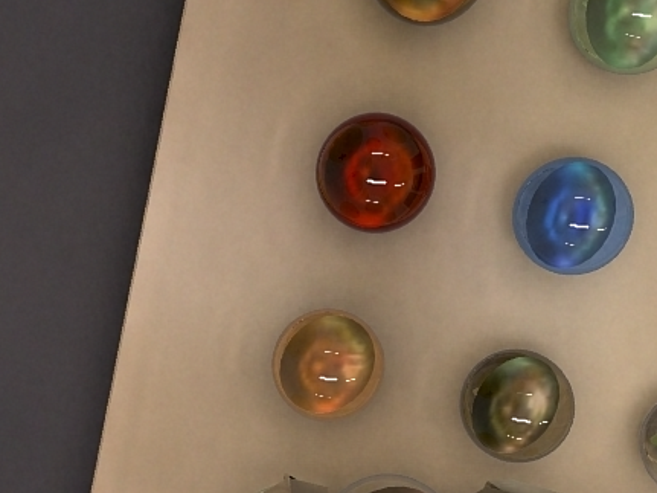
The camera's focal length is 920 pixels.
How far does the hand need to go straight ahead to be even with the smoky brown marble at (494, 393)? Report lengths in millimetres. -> About 17 millimetres.
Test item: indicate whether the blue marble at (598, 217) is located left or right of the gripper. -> My answer: right.
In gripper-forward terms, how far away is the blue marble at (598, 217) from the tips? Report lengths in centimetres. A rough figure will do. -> 2 centimetres from the fingertips.
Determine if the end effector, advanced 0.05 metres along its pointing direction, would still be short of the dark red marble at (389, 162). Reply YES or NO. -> NO
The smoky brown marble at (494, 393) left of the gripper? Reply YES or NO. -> NO
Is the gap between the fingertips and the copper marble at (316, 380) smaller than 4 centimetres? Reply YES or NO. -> YES
